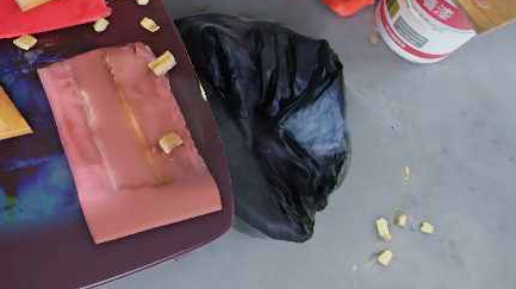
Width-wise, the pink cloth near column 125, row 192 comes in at 147 millimeters.
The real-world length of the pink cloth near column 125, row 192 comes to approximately 248 millimeters.
